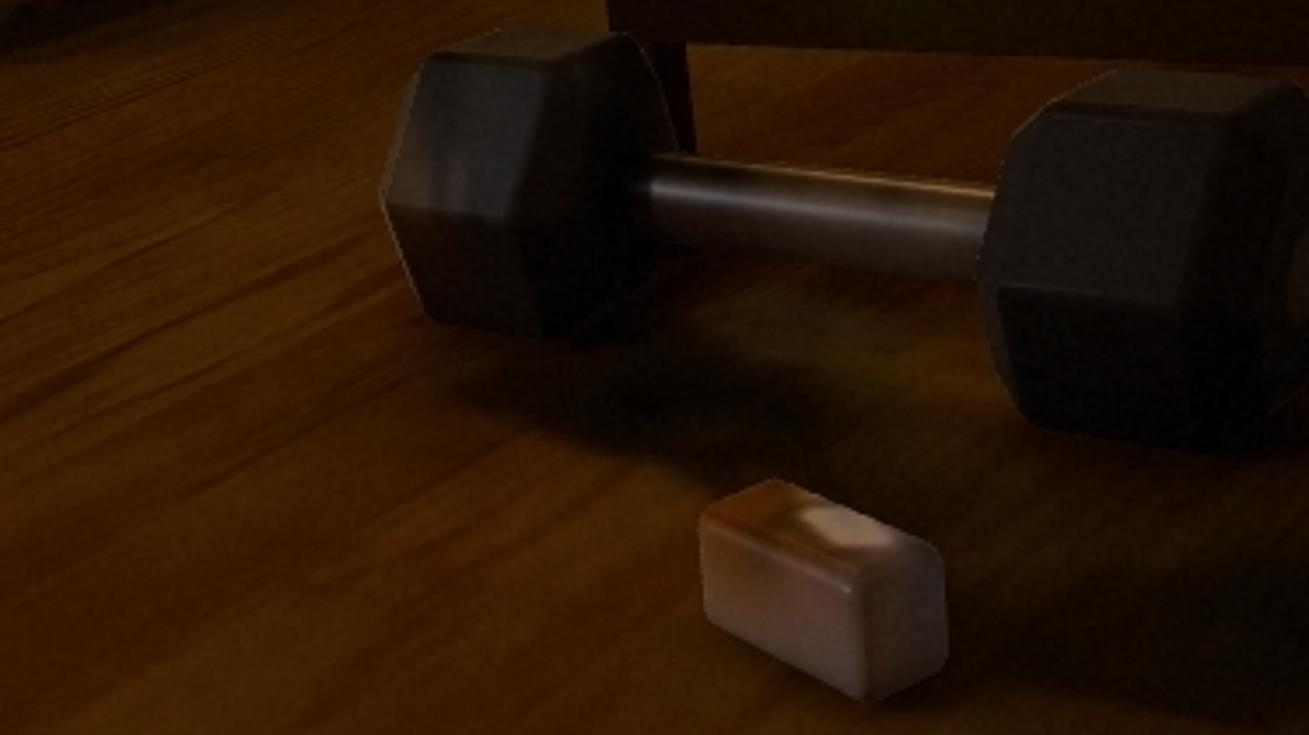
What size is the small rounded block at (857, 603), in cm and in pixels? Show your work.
Actual size ≈ 5.5 cm
Endpoints: (700, 525), (948, 649)
Size in the image = √((948 - 700)² + (649 - 525)²) = 277 px
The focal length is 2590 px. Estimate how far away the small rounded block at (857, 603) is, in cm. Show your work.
Depth = focal length · actual size / size in the image = 2590 · 5.5 / 277 = 51.4 cm
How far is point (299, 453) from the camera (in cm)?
64.4
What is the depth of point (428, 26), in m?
1.150
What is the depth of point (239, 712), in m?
0.508
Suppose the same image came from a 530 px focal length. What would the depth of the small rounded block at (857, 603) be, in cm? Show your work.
Depth = focal length · actual size / size in the image = 530 · 5.5 / 277 = 10.5 cm
